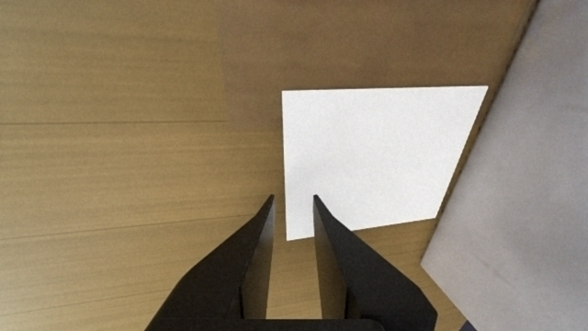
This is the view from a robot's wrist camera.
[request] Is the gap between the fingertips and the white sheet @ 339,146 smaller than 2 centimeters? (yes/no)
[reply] no
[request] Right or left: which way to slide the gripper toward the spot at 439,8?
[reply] right
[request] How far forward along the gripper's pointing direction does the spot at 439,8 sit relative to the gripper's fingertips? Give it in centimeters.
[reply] 0.8 centimeters
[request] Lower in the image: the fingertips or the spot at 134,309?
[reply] the spot at 134,309
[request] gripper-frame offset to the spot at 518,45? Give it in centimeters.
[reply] 14.3 centimeters to the right; 9.8 centimeters up; 2.2 centimeters forward
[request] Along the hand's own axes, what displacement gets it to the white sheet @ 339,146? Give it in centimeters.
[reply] 3.0 centimeters to the right; 3.5 centimeters up; 1.1 centimeters forward
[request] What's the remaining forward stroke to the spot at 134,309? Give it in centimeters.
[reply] 0.9 centimeters
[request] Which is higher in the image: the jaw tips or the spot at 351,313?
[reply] the jaw tips
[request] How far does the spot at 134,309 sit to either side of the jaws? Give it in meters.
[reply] 0.133 meters to the left
